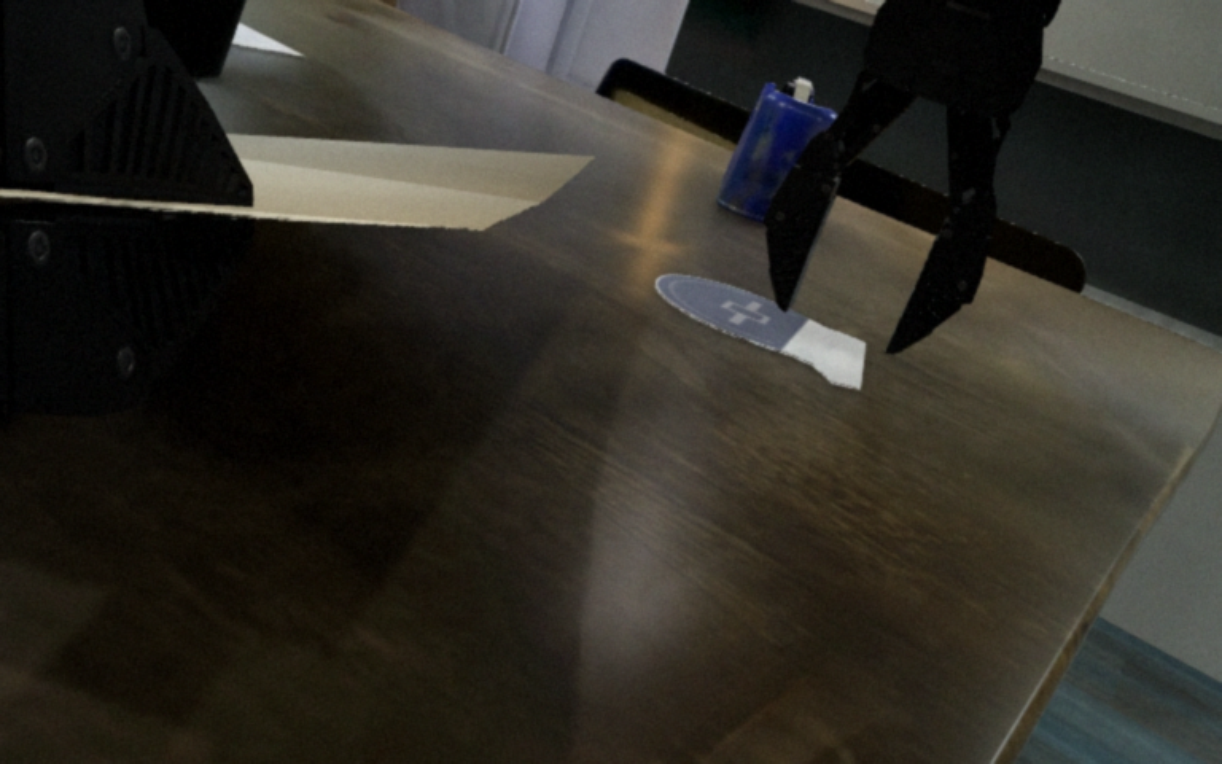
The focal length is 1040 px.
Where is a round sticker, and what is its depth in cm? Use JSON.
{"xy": [697, 293], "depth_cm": 59.9}
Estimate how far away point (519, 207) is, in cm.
36.2
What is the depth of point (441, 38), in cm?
148.5
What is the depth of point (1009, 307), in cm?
90.4
